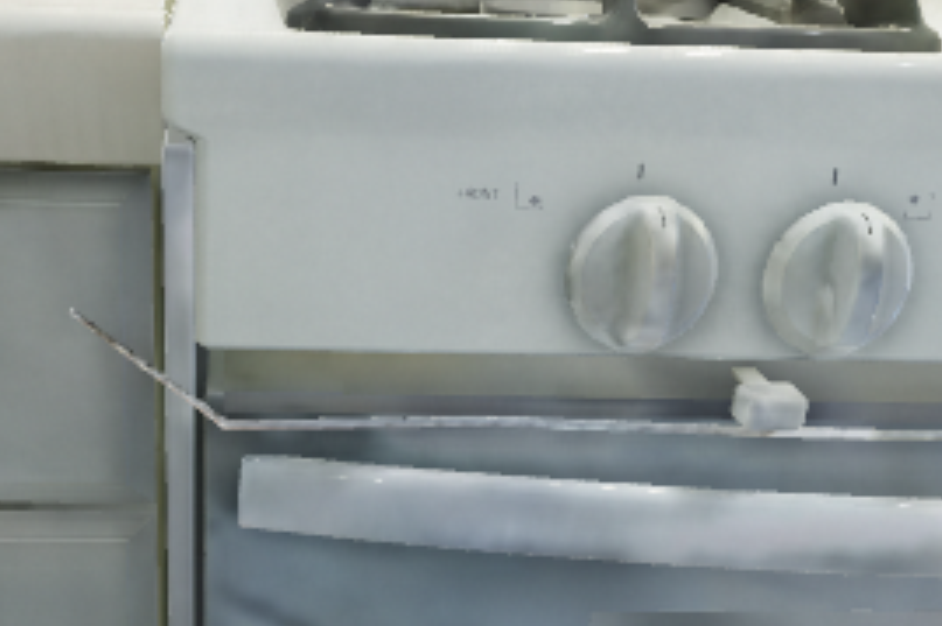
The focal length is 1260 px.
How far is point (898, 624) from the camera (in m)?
0.55
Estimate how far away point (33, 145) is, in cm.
48.4
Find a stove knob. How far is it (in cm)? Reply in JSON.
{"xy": [866, 267], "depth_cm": 44.1}
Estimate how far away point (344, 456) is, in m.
0.50
